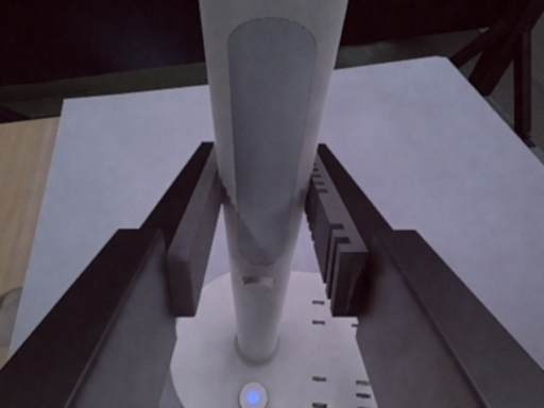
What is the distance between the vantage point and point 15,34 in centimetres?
97.1

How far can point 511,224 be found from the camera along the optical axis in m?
0.310

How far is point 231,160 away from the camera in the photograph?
6.5 cm

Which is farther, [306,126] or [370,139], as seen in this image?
[370,139]

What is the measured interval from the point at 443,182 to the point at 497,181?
0.055 m

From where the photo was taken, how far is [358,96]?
1.367ft

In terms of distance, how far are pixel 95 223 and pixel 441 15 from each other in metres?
1.367

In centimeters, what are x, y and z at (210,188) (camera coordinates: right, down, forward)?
(-1.2, -0.3, 6.6)

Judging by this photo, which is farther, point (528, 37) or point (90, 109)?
point (528, 37)

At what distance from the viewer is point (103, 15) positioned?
97.8 centimetres

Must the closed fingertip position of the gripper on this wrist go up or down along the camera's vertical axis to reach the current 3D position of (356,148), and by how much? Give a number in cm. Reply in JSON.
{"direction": "up", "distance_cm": 4.9}

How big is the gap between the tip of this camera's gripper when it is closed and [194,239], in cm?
5.1

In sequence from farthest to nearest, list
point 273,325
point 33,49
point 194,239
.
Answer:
point 33,49 → point 273,325 → point 194,239

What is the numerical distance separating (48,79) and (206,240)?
4.310 feet

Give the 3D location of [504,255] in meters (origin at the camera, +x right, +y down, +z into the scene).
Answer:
(0.200, 0.044, 0.292)

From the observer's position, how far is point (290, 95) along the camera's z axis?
0.051 metres

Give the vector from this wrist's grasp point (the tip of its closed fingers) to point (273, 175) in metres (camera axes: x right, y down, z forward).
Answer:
(0.003, 0.006, -0.032)

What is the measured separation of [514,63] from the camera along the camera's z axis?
1252 mm

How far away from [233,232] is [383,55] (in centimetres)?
180.6

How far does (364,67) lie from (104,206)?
36.2 cm

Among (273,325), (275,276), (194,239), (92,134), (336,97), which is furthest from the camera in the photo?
(336,97)

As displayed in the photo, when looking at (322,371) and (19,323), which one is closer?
(322,371)

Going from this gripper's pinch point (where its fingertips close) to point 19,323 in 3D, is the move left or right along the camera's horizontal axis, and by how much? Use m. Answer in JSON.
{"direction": "left", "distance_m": 0.184}

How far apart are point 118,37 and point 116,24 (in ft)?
0.127

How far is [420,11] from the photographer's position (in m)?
1.173

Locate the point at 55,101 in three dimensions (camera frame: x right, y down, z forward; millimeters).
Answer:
(-889, -422, 1394)

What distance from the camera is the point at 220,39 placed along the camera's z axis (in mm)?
47
